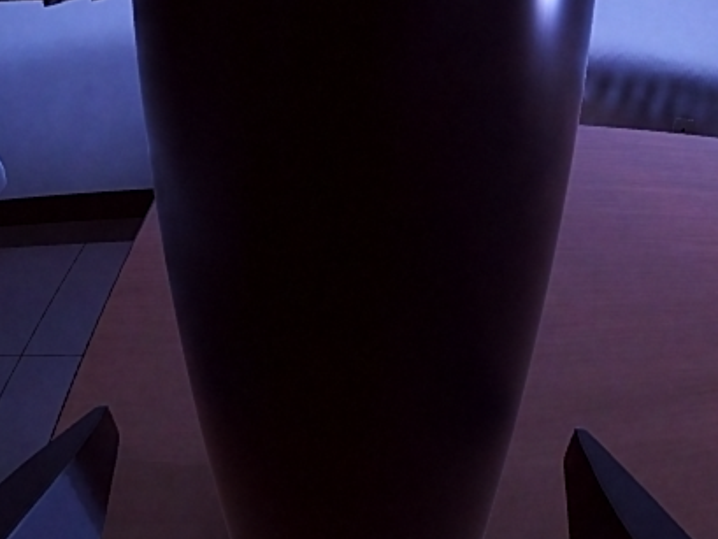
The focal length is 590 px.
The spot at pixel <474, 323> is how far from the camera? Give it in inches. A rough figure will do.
about 3in
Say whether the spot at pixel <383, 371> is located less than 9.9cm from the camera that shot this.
yes
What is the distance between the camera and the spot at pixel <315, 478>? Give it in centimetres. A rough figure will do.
about 9cm
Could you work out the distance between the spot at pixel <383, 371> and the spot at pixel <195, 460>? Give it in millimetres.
about 137mm
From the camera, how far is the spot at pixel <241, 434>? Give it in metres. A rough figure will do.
about 0.09m
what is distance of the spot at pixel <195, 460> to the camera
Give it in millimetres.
about 188mm
